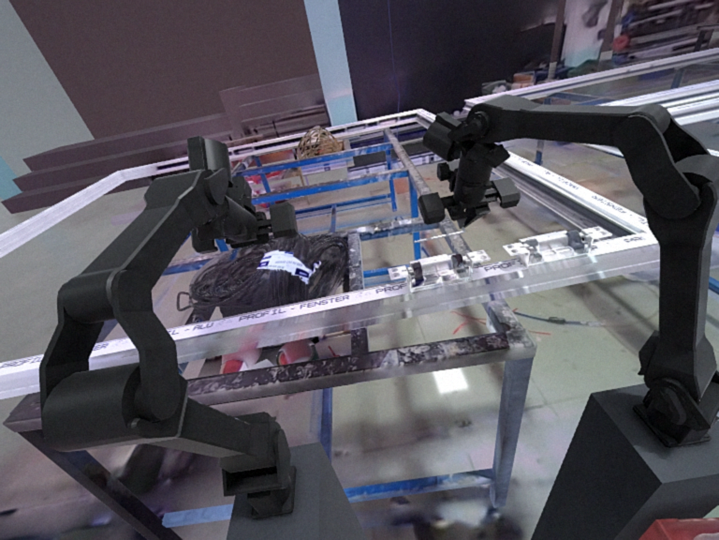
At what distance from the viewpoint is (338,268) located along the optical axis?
103.1cm

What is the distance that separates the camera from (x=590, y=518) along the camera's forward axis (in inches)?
24.49

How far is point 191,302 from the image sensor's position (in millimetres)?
942

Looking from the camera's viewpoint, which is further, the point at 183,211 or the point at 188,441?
the point at 183,211

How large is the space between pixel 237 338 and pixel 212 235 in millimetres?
395

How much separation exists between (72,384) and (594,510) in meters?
0.846

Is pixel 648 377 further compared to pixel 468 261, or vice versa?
pixel 468 261

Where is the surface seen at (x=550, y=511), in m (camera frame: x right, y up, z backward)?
(0.487, -0.616, -0.800)

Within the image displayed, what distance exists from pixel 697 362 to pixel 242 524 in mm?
664

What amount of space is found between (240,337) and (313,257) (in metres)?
0.314

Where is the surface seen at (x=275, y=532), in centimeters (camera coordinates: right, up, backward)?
(-12.3, -38.3, -45.9)

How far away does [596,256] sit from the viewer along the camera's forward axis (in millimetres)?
718

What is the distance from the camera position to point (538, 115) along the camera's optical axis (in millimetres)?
409

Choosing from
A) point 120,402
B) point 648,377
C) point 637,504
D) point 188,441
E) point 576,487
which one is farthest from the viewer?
point 576,487

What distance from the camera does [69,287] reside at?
23.7 cm

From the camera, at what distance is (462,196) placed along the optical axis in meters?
0.579

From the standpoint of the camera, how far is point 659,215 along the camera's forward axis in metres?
0.345

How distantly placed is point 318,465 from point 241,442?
7.81 inches

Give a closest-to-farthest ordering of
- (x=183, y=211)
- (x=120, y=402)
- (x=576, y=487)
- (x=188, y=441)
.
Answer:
(x=120, y=402)
(x=188, y=441)
(x=183, y=211)
(x=576, y=487)

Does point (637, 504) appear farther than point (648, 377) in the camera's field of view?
Yes

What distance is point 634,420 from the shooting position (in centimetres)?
49.7

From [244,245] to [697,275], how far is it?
63.8cm

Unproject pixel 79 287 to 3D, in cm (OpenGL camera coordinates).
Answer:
(-21.1, -1.3, -23.6)
